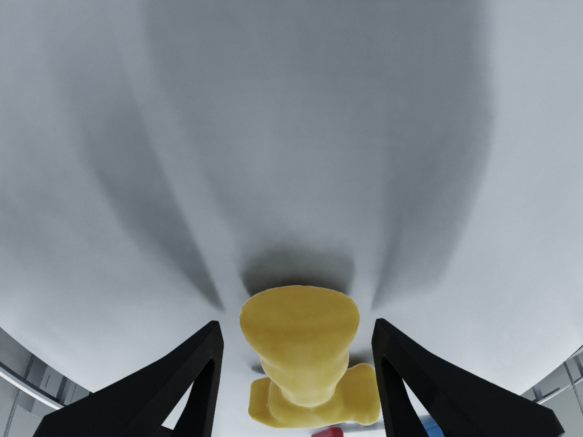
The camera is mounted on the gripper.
Find the gripper displacement, left-right and up-down in the camera view, that aligns it with pixel (230, 404). A rough figure will do. Answer in a sentence. Answer: Lining up the fingers on pixel (230, 404) means moving them 6 centimeters to the left and 17 centimeters down.
Where is pixel (21, 279) left-right relative to the gripper fingers, and how far? A rough figure will do. Answer in a sentence. Answer: The side offset from the fingertips to pixel (21, 279) works out to 17 centimeters to the left.
Please tell me how far I should go up or down in the tool frame to center on pixel (115, 290). A rough figure will do. Answer in a sentence. Answer: From the hand camera's perspective, pixel (115, 290) is offset from the gripper centerline by 1 centimeter up.
Identify whether pixel (115, 290) is left or right of the gripper in the image. Answer in a sentence. Answer: The lateral correction needed for pixel (115, 290) is to the left.
What's the along-axis gap between the gripper tips and pixel (230, 404)? A rough figure will do. Answer in a sentence. Answer: The approach depth from the fingertips to pixel (230, 404) is about 6 centimeters.
What's the z-distance of pixel (21, 279) from the camera? A rough figure will do. Answer in a sentence. Answer: The camera is separated from pixel (21, 279) by 11 centimeters.
